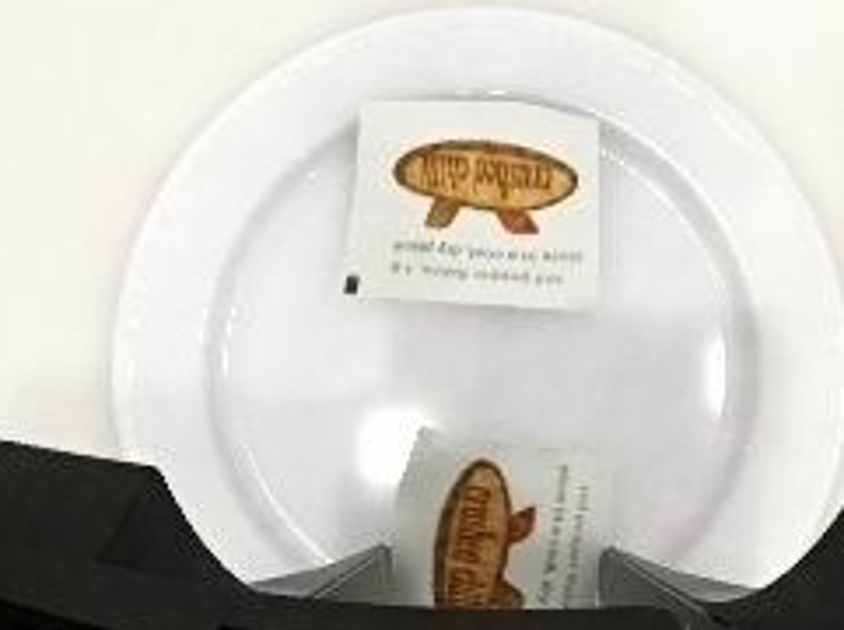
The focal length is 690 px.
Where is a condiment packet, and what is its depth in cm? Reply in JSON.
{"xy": [527, 236], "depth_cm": 16.8}
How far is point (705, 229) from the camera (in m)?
0.173
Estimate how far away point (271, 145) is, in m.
0.174
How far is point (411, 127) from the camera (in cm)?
17.0
